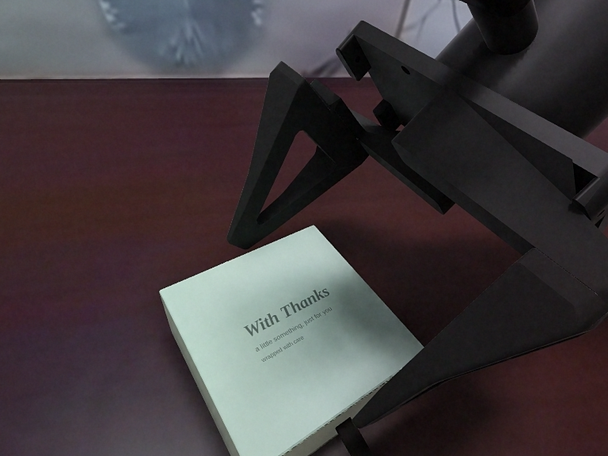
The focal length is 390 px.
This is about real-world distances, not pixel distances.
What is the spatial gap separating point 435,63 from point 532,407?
159 millimetres

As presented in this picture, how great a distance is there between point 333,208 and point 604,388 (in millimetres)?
170

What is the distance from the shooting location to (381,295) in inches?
8.44

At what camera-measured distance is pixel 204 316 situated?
156 millimetres

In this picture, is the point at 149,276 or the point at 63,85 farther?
the point at 63,85

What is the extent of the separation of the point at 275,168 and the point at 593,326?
11.8 cm

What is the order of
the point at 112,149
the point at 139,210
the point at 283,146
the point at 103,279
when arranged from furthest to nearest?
the point at 112,149 > the point at 139,210 > the point at 103,279 > the point at 283,146

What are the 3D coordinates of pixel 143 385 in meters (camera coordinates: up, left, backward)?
(-0.069, 0.070, -0.170)

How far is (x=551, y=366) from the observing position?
0.194 meters

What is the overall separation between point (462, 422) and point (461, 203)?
0.110 metres

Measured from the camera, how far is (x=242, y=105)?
1.117 feet

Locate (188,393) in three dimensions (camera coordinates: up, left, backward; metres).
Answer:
(-0.072, 0.050, -0.169)

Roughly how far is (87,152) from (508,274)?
0.923 ft

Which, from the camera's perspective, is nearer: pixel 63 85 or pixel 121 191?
pixel 121 191

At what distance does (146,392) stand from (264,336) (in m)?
0.062

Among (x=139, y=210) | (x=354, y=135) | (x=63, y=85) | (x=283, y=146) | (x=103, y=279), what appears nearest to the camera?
(x=283, y=146)

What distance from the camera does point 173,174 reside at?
26.9 cm

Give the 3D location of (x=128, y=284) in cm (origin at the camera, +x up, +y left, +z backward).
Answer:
(-3.0, 9.2, -20.5)

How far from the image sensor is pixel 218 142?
0.299 metres

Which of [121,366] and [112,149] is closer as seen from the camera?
[121,366]

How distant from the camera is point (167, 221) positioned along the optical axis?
23.8 cm

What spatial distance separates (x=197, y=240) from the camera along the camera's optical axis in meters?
0.230

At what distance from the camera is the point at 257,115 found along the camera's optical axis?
332mm
